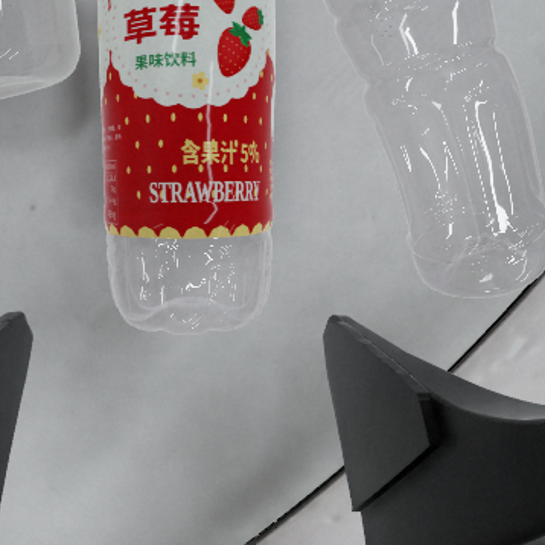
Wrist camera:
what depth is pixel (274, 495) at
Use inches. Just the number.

10.8

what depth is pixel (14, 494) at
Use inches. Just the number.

9.9

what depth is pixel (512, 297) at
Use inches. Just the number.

10.1

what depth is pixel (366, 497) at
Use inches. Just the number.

4.5

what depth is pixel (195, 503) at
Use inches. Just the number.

10.6

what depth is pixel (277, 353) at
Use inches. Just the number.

9.7

